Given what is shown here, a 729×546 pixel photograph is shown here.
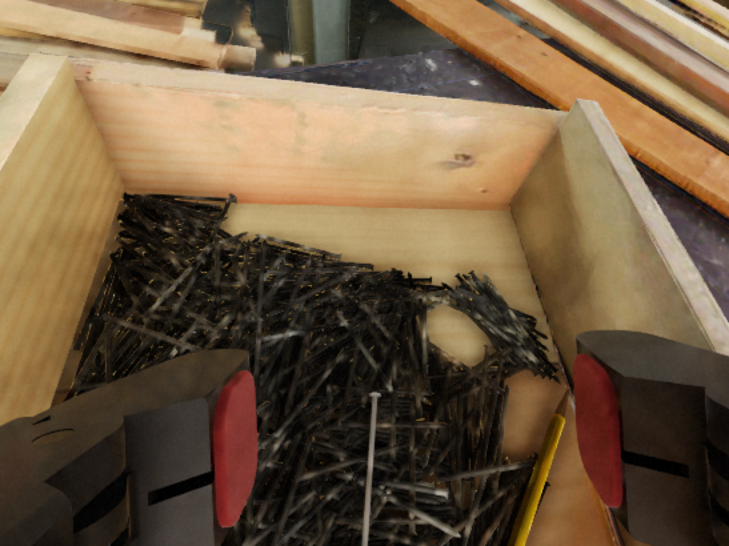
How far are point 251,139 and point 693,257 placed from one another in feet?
1.110

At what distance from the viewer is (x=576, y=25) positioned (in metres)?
0.450

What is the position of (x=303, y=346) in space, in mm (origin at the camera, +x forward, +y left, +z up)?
(210, 27, -34)

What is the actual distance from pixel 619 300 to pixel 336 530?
0.151 metres

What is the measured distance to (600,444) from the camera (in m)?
0.104

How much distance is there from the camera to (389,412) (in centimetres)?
20.2

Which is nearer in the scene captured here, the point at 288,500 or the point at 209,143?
the point at 288,500

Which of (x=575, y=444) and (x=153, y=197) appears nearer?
(x=575, y=444)

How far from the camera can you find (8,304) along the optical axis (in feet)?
0.518

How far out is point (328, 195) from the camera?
26.0 centimetres

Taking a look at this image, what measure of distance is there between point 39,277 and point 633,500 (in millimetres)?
206

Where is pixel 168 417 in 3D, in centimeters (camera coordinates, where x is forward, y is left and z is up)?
(10.2, 4.2, -3.1)

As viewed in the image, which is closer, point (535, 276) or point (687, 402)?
point (687, 402)

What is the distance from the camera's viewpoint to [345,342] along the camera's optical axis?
21.5 cm

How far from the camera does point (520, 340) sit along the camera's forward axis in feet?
0.728

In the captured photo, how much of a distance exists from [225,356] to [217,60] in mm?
710

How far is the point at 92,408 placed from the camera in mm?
105
